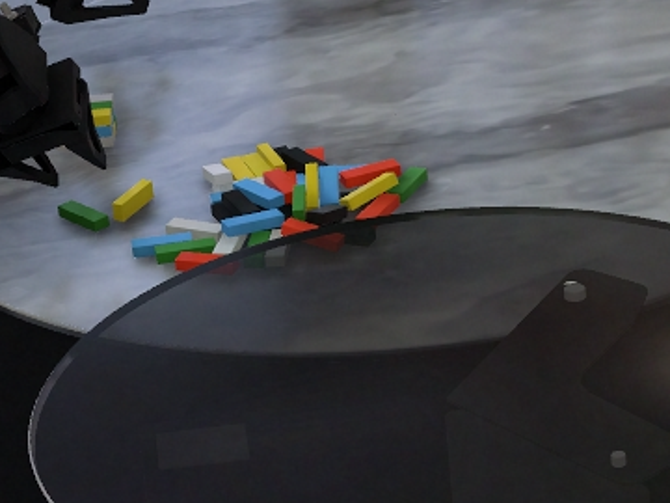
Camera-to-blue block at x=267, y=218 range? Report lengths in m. 3.07 metres
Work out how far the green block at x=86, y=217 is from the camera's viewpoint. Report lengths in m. 3.12 metres
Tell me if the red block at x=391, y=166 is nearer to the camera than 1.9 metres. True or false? False
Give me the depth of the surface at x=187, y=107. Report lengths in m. 3.34 metres
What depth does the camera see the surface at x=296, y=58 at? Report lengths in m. 3.42 metres
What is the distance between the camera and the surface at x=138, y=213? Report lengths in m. 3.15 metres
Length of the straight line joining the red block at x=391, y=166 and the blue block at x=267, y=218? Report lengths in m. 0.13 metres
